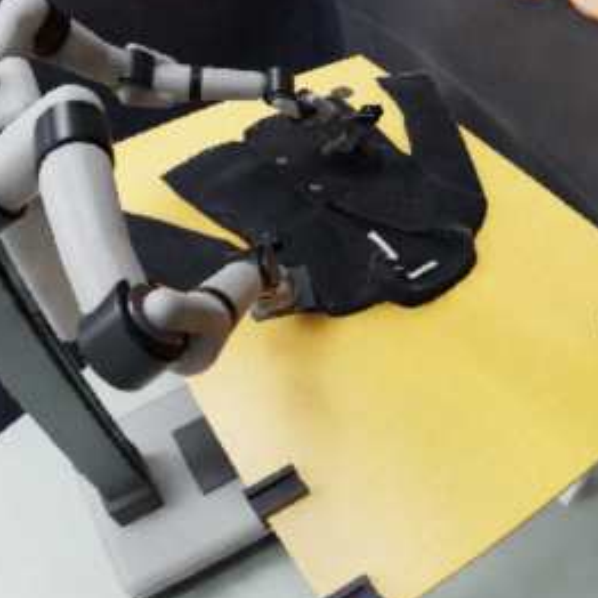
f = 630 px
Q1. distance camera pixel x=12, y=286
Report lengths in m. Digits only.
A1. 0.90

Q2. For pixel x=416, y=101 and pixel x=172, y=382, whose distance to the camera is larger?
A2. pixel x=172, y=382

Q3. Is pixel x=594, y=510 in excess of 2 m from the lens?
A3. No

